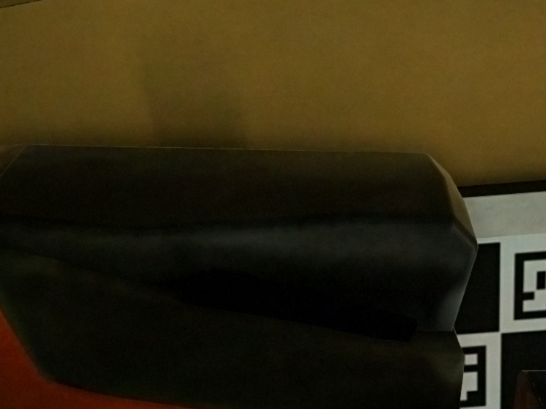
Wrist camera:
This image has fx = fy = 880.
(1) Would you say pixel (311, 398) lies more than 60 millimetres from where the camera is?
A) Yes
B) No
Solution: A) Yes
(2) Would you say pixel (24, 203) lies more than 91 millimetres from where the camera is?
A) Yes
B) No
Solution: A) Yes
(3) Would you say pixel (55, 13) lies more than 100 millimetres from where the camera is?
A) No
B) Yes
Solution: B) Yes
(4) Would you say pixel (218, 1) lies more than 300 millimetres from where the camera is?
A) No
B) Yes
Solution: A) No
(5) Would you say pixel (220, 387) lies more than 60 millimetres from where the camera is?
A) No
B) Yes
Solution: B) Yes
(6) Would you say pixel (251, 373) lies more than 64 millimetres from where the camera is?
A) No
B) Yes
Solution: B) Yes
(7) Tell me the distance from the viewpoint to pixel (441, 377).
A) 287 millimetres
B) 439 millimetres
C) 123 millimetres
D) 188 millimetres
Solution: C) 123 millimetres
